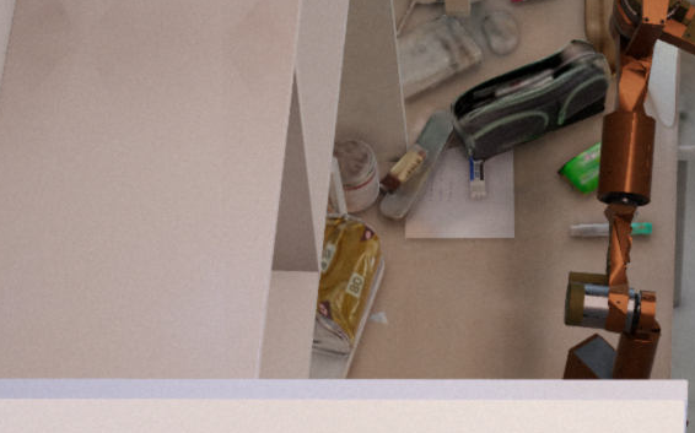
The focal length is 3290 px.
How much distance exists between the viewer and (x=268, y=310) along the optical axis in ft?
11.150

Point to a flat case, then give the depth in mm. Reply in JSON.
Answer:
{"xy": [440, 137], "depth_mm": 4278}

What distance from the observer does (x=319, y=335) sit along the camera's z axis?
159.56 inches

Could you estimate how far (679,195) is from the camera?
4.770m

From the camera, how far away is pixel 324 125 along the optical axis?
353.4 centimetres

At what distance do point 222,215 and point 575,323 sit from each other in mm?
702

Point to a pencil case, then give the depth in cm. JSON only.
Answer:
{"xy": [518, 109], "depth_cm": 420.9}

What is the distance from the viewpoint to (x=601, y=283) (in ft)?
11.822

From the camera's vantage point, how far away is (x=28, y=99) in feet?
10.130

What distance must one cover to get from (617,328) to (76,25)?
77.5 cm

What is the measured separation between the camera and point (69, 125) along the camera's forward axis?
3.068 meters

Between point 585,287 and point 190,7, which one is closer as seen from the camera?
point 190,7

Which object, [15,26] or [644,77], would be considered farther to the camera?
[644,77]

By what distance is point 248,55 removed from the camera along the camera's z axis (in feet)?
10.179

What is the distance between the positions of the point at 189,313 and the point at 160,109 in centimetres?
23.1

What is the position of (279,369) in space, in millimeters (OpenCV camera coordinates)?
(-70, 157, 3355)

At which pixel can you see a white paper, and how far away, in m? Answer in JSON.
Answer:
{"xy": [473, 215], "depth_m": 4.220}

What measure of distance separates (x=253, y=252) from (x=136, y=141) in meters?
0.170

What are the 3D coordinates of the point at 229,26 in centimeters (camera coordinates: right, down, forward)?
(-11.3, -18.1, 312.4)
